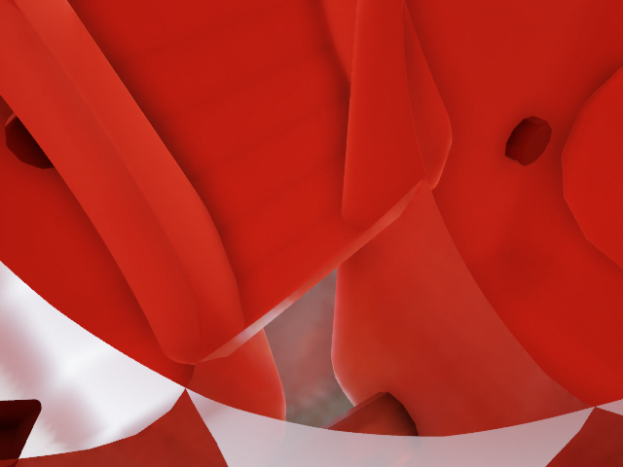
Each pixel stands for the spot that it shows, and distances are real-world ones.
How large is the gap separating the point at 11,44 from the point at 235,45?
0.012 m

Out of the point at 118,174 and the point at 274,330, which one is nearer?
the point at 118,174

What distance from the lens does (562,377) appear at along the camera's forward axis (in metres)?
0.038

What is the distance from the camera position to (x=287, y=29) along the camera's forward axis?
26 mm

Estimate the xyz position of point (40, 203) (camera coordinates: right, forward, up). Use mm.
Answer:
(-19, 30, 2)

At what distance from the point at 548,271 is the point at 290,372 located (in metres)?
0.041

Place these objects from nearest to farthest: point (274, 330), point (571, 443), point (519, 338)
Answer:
point (571, 443), point (519, 338), point (274, 330)

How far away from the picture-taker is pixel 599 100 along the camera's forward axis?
3.5cm

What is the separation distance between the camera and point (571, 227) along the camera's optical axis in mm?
42

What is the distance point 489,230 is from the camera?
42 mm

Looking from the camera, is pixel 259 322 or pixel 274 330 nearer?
pixel 259 322

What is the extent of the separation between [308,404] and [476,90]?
0.051 m

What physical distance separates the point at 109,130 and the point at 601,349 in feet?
0.146

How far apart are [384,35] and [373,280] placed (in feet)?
0.040

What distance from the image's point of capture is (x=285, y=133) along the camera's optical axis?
0.028 metres

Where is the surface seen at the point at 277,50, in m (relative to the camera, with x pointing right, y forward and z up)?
(-0.002, 0.026, 0.011)

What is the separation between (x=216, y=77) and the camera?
0.027 metres

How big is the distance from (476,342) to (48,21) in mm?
21

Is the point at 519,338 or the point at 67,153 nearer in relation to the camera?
the point at 67,153

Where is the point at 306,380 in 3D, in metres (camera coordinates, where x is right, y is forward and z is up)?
(-0.001, 0.065, -0.023)

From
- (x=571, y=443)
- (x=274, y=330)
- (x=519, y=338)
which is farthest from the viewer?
(x=274, y=330)

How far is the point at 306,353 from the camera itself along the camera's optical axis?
0.228 feet

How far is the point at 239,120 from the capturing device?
0.093 ft
